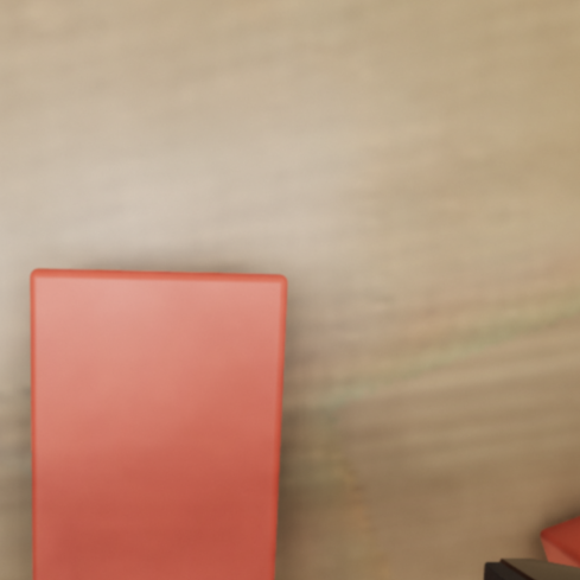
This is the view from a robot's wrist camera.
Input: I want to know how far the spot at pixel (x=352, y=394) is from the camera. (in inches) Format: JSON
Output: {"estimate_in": 4.7}
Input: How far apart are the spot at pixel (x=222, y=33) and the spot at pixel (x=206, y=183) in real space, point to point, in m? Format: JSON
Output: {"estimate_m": 0.021}
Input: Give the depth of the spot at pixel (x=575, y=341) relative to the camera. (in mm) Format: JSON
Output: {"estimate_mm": 124}
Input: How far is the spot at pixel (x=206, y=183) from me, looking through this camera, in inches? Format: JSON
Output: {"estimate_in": 4.5}
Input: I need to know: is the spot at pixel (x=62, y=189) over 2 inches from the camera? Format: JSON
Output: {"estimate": true}
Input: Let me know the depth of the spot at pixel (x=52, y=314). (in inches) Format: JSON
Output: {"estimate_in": 3.3}
